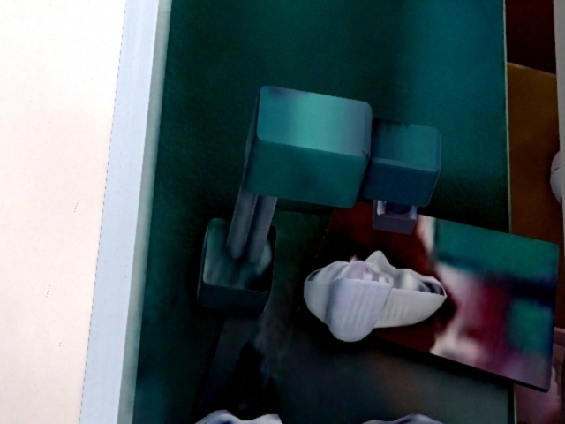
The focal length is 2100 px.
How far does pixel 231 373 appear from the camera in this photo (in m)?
2.175

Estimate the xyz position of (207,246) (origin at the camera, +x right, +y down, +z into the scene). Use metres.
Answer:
(-0.080, 0.037, 2.209)

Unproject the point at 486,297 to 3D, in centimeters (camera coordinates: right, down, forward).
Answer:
(22.0, 9.2, 225.3)

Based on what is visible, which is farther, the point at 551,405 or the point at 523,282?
the point at 551,405

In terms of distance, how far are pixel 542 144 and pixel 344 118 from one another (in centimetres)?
81.8

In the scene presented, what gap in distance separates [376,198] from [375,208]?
0.185 ft

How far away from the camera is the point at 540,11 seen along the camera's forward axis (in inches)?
121.92

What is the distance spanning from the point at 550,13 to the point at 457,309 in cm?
96.8

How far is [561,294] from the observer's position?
9.977 ft

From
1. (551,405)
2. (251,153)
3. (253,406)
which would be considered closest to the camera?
(251,153)

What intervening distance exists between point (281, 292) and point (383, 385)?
150 millimetres

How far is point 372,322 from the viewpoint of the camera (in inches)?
84.98

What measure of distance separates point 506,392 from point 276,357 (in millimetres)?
247

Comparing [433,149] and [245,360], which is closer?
[433,149]

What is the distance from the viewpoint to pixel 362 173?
201.6 centimetres

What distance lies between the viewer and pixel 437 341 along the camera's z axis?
7.251 feet

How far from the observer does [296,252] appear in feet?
7.468

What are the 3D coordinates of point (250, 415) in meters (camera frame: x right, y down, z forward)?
(-0.033, 0.209, 2.150)

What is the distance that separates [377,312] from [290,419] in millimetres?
142

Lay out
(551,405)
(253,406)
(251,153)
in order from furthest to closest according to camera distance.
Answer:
(551,405) > (253,406) > (251,153)

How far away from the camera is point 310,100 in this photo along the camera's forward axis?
6.634 feet

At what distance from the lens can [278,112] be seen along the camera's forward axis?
79.00 inches
